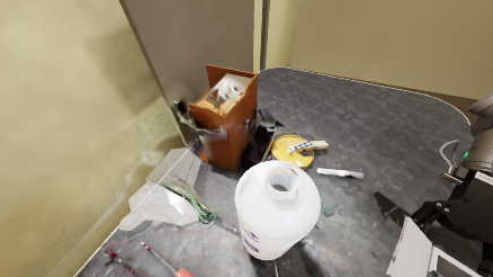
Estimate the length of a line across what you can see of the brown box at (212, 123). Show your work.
Physical size ≈ 22.2 cm
Opposite edges: (205, 161), (223, 67)
Size in pixels = sqrt((223 - 205)^2 + (161 - 67)^2) = 96 px
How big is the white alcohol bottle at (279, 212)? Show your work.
Physical size ≈ 9.8 cm
Opposite edges: (269, 161), (287, 249)
Size in pixels = sqrt((287 - 269)^2 + (249 - 161)^2) = 90 px
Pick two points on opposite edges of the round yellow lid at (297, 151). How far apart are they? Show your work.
Physical size ≈ 10.1 cm
Opposite edges: (273, 144), (314, 157)
Size in pixels = sqrt((314 - 273)^2 + (157 - 144)^2) = 43 px
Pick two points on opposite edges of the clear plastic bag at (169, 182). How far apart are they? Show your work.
Physical size ≈ 14.0 cm
Opposite edges: (166, 155), (174, 223)
Size in pixels = sqrt((174 - 166)^2 + (223 - 155)^2) = 68 px
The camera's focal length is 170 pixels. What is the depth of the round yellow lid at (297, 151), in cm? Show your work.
Distance = focal length * physical size / size in pixels = 170 * 10.1 / 43 = 39.9 cm
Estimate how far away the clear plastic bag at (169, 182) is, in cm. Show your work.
Distance = focal length * physical size / size in pixels = 170 * 14.0 / 68 = 35.0 cm
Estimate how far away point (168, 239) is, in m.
0.318
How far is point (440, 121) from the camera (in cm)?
49.7
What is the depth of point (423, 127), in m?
0.481
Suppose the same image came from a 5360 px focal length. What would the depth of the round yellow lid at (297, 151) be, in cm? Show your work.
Distance = focal length * physical size / size in pixels = 5360 * 10.1 / 43 = 1259.0 cm
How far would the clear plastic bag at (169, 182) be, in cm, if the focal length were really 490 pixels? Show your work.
Distance = focal length * physical size / size in pixels = 490 * 14.0 / 68 = 100.9 cm
